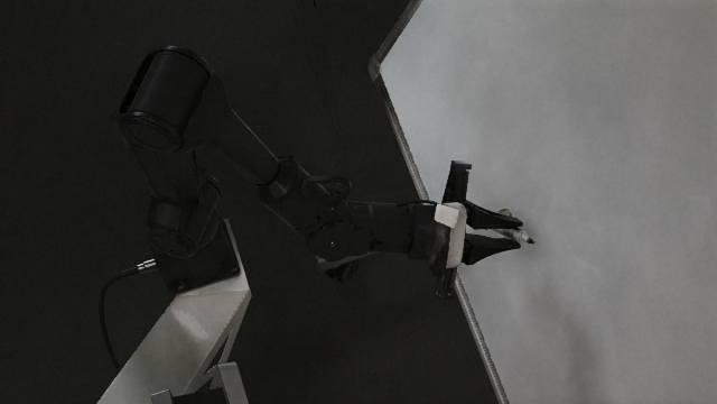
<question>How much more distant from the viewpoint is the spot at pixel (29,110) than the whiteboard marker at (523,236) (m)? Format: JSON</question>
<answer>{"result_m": 1.21}</answer>
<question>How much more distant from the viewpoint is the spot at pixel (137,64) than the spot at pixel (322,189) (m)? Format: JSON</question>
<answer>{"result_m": 1.33}</answer>
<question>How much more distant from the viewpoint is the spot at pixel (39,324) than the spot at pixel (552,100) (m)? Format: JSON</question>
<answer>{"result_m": 0.94}</answer>
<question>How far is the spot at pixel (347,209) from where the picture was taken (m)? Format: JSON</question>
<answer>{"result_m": 1.57}</answer>
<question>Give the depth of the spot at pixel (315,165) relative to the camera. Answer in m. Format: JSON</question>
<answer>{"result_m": 2.71}</answer>
